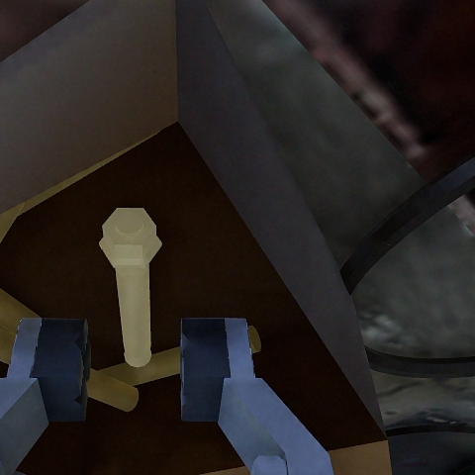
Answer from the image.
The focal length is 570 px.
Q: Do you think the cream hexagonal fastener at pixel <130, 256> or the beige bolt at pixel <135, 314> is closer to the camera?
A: The cream hexagonal fastener
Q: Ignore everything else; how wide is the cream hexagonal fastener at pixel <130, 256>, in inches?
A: Roughly 0.5 in
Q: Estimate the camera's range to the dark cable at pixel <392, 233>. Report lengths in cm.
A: Roughly 13.7 cm
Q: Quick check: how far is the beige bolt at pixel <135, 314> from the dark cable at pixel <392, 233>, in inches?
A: Roughly 2.6 in
